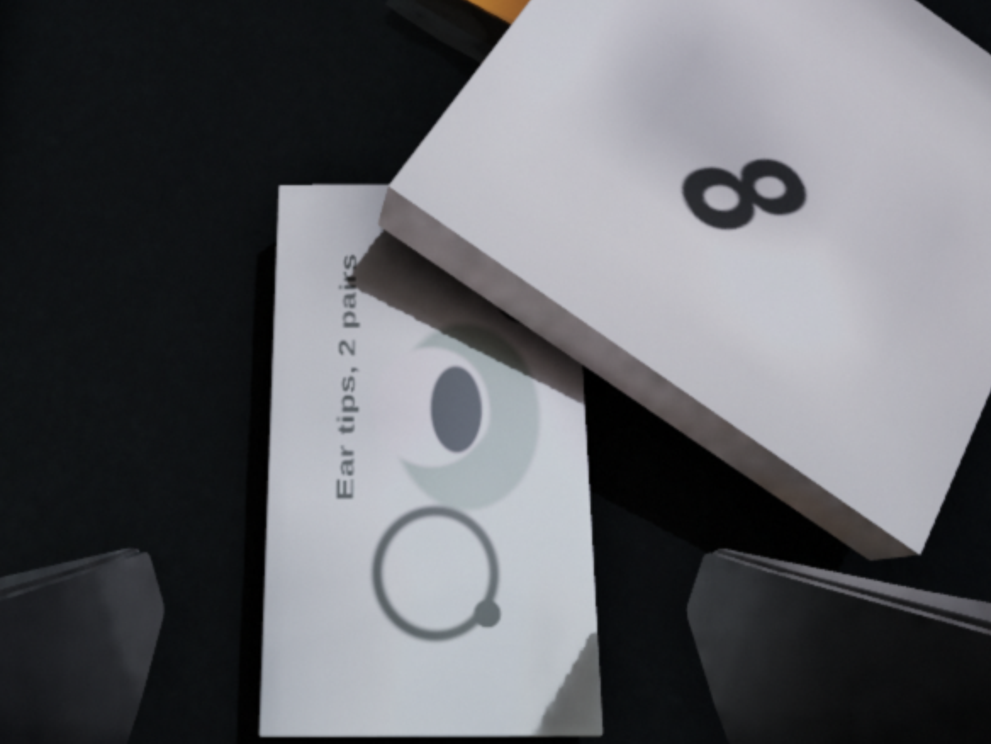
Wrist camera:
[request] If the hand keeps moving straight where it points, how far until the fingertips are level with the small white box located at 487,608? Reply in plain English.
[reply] About 0.4in, forward only.
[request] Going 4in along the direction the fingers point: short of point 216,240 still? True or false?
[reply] false
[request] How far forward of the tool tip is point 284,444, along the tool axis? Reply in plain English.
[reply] 1.1in in the pointing direction.
